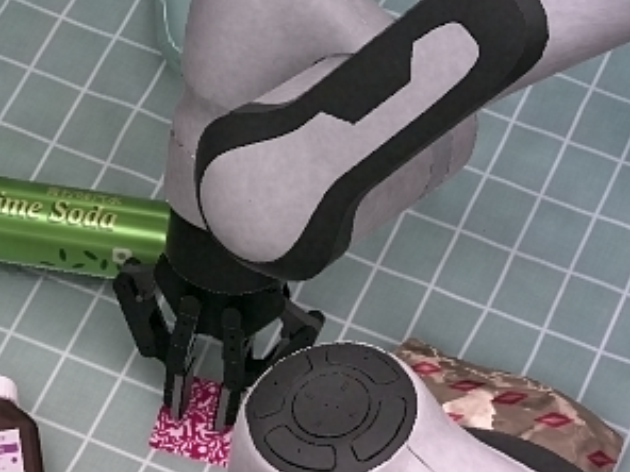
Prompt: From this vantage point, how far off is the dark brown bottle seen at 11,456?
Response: 1.89 meters.

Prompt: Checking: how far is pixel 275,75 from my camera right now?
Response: 1.73 meters.

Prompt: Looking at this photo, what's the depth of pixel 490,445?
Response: 1.28 meters.

